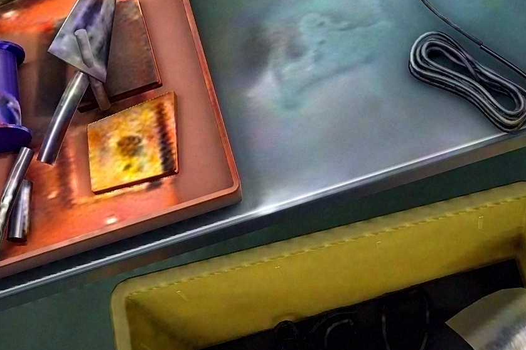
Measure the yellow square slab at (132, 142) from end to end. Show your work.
True size ≈ 7.9 cm
Opposite edges: (88, 154), (178, 131)
Size in pixels = √((178 − 88)² + (154 − 131)²) = 93 px
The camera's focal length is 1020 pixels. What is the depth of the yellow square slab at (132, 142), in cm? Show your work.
Depth = focal length × true size / size in pixels = 1020 × 7.9 / 93 = 86.6 cm
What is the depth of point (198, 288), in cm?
117.4
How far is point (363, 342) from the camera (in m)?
1.344
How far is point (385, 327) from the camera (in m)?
1.337
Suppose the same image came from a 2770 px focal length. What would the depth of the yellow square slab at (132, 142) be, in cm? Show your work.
Depth = focal length × true size / size in pixels = 2770 × 7.9 / 93 = 235.3 cm
